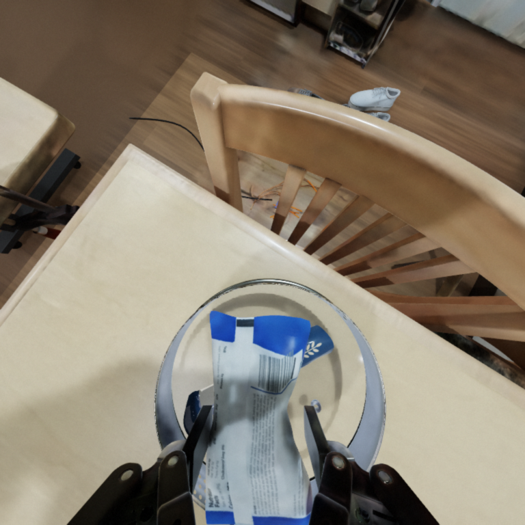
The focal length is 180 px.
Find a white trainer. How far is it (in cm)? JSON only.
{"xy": [370, 100], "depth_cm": 106.1}
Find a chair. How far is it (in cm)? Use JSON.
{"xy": [248, 113], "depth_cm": 17.5}
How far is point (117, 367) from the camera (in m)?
0.234
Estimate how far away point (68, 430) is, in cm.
22.7
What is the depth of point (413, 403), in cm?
22.8
